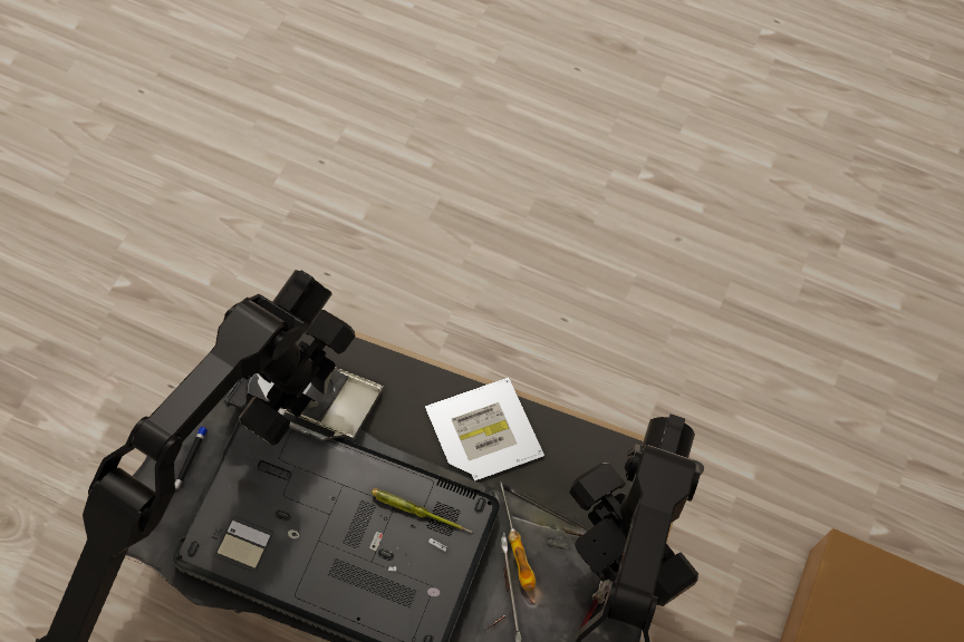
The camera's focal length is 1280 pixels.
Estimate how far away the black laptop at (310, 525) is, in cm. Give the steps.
Real size ≈ 37.7 cm
Opposite edges: (208, 486), (469, 586)
Size in the image = √((469 - 208)² + (586 - 486)²) = 280 px
Distance = focal length · real size / size in the image = 1280 · 37.7 / 280 = 172.3 cm
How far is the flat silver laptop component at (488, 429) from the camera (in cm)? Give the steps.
Real size ≈ 13.0 cm
Opposite edges: (441, 446), (526, 416)
Size in the image = √((526 - 441)² + (446 - 416)²) = 90 px
Distance = focal length · real size / size in the image = 1280 · 13.0 / 90 = 184.9 cm
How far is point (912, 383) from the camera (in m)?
2.179
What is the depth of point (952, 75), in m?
2.488
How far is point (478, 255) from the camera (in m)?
2.277
